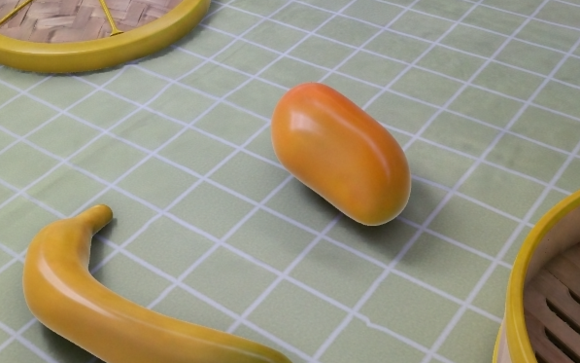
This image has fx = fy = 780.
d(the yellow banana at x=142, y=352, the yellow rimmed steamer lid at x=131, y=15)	35.4 centimetres
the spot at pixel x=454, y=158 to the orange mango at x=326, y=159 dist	10.8 centimetres
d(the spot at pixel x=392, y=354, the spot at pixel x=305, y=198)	12.9 centimetres
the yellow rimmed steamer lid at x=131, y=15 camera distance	64.6 centimetres
